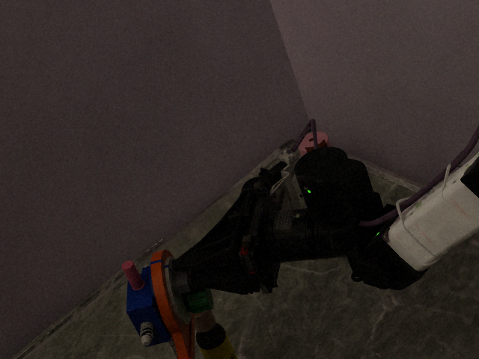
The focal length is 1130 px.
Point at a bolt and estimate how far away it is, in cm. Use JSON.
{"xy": [148, 325], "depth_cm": 121.9}
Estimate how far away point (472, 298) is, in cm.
145.1
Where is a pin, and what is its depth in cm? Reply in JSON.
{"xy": [131, 274], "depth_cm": 121.5}
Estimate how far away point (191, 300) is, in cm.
124.9
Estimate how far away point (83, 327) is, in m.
1.639
